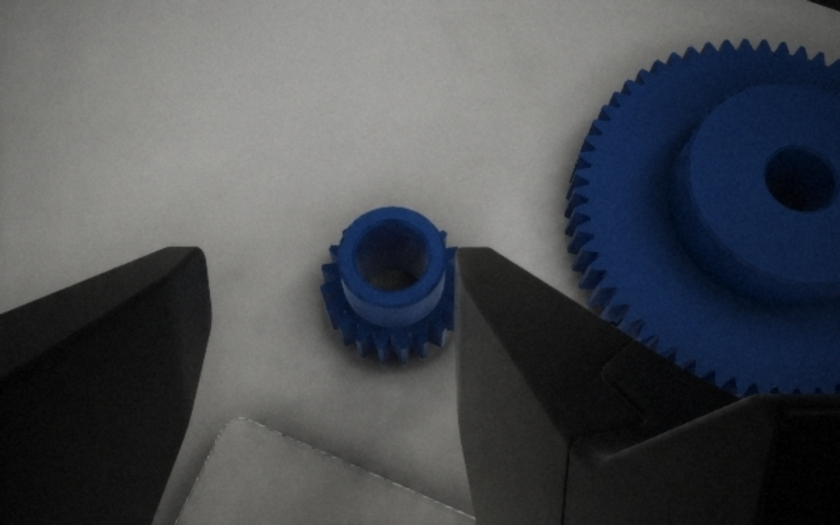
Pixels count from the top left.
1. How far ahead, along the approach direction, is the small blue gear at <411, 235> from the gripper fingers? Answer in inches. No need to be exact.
In the gripper's forward direction, the gap from the tips to the small blue gear at <411, 235> measures 1 inch.
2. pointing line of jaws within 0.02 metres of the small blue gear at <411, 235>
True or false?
True.
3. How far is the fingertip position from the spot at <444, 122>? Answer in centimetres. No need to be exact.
From the end effector fingertips to the spot at <444, 122> it is 6 centimetres.
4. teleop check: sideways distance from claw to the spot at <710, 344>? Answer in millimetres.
Laterally, the spot at <710, 344> lies away from the gripper tips by 54 millimetres to the right.
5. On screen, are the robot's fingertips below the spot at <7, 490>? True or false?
False.
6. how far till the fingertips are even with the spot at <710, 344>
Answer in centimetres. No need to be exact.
Looking down the gripper's axis, the fingertips are behind the spot at <710, 344> by 2 centimetres.
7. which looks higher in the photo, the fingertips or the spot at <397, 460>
In the photo, the fingertips appear higher than the spot at <397, 460>.
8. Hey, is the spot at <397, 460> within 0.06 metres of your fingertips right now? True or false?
True.
